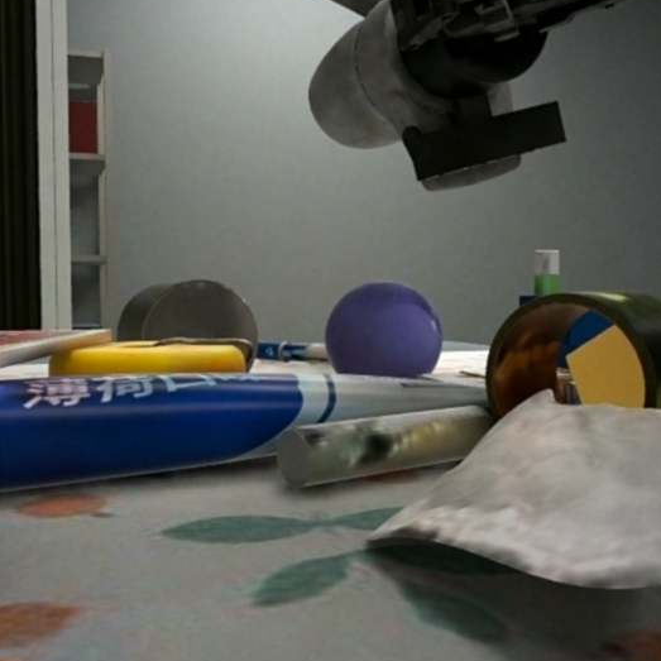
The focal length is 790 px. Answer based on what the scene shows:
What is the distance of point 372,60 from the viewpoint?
48.5 cm

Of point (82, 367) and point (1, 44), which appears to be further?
point (1, 44)

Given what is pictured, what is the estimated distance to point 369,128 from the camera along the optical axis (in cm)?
55.3

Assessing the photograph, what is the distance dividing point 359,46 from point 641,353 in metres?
0.34

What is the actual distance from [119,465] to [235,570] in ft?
0.27

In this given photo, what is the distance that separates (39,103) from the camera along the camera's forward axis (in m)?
1.34

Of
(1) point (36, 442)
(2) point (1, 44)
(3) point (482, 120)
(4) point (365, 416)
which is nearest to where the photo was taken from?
(1) point (36, 442)

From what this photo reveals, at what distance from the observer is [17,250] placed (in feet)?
4.33

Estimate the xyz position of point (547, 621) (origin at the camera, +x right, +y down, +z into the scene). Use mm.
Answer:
(38, 50, 139)

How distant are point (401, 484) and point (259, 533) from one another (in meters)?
0.06

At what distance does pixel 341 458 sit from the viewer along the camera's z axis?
0.751ft

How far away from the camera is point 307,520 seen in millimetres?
199

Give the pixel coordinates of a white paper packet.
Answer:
[587,528]

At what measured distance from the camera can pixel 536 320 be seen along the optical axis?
0.866 feet

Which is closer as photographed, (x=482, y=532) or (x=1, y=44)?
(x=482, y=532)

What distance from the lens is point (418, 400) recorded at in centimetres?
27.4

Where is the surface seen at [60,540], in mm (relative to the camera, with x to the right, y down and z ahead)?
(-63, 49, 182)

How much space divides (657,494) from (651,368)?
9.7 cm
